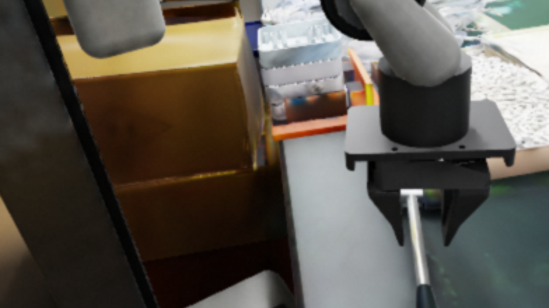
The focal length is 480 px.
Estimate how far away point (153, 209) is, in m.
1.106
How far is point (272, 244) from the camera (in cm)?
121.2
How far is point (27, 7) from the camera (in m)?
0.492
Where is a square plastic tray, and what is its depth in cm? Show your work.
Position in the image: (270, 42)
Edges: (257, 49), (339, 36)
Size in the image = √((339 − 257)² + (49 − 36)²) = 83 px
Real size ≈ 11.1 cm
Distance = focal length × real size ÷ size in the image = 480 × 11.1 ÷ 83 = 64.2 cm
